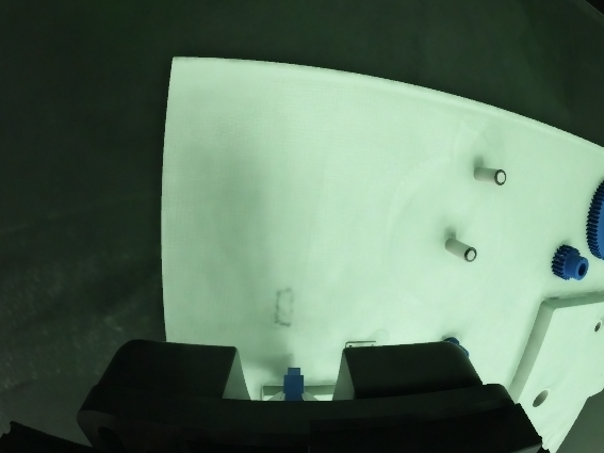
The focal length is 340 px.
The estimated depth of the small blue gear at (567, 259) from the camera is 172 mm.
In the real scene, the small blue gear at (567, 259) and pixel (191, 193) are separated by 222 mm, point to point.
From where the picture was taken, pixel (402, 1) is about 141 mm away.
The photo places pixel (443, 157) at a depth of 156 mm.
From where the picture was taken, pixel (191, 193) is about 144 mm away.
